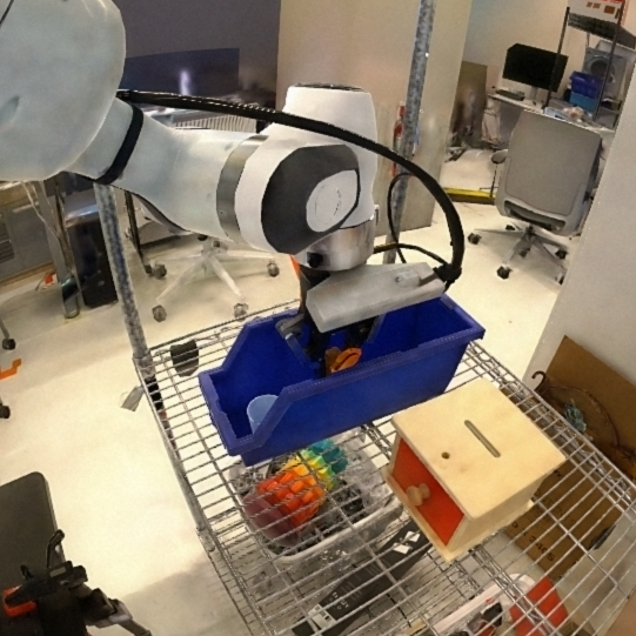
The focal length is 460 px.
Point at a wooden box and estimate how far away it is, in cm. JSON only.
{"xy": [482, 483], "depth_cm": 45.0}
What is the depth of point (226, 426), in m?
0.51
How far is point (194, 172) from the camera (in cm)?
31.3
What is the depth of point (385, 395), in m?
0.60
